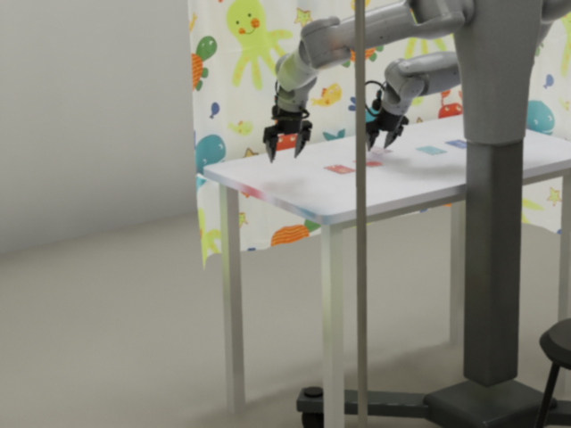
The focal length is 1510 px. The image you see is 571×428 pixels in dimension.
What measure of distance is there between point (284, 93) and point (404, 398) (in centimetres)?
91.0

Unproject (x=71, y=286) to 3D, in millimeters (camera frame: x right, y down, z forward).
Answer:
(-776, 264, 5479)

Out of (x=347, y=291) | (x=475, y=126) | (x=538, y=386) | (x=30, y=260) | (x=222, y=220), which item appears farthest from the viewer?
(x=30, y=260)

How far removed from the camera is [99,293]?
5401 millimetres

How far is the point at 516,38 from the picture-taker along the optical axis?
3.76 meters

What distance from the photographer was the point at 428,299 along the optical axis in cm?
527.6

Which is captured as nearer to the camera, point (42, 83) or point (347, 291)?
point (347, 291)

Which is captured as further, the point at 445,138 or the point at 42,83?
the point at 42,83

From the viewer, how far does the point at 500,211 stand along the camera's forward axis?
12.778 feet

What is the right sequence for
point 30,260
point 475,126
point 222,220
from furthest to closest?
1. point 30,260
2. point 222,220
3. point 475,126

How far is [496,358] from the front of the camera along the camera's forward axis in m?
4.01

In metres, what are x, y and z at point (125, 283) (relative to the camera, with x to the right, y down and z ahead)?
(-0.584, 0.252, 5.503)

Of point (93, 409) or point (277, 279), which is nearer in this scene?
point (93, 409)

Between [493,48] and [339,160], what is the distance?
2.239 ft

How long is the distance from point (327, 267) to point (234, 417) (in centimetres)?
73.7

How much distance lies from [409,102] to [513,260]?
522 mm

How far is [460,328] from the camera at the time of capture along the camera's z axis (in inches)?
191.13

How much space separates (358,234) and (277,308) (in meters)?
1.62

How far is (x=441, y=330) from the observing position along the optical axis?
4.99 meters

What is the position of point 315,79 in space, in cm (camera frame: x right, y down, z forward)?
(7.8, -35.0, 392.8)

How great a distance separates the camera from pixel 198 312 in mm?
5200

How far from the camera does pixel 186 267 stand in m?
5.66

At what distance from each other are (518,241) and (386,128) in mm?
501
